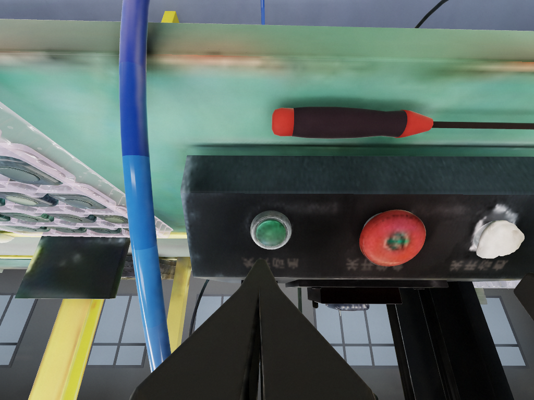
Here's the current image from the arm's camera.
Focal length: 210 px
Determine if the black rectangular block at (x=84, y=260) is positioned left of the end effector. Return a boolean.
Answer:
true
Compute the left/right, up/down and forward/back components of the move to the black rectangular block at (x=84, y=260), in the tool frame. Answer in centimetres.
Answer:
left: 30.2, down: 15.5, forward: 19.2
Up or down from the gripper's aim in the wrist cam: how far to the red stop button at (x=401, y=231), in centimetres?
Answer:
up: 1.0
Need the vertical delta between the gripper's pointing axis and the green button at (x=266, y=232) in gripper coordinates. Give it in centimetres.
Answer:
up: 0.3
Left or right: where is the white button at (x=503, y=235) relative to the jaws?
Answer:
right
